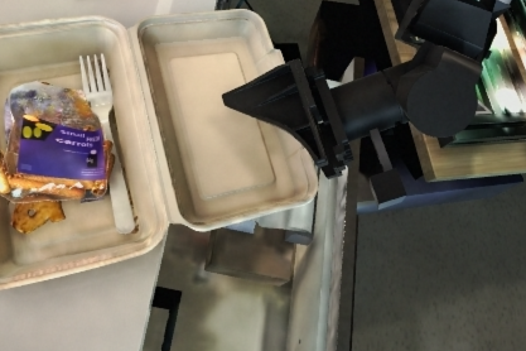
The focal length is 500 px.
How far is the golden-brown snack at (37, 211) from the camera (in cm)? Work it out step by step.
True span ≈ 2.2 cm
Endpoints: (36, 202), (39, 226)
Apparent span = √((39 − 36)² + (226 − 202)²) = 24 px
Distance from the camera = focal length × true span ÷ apparent span = 500 × 2.2 ÷ 24 = 45.8 cm
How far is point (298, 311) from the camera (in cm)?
83.0
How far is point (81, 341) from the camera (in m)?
0.417
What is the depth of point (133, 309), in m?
0.435
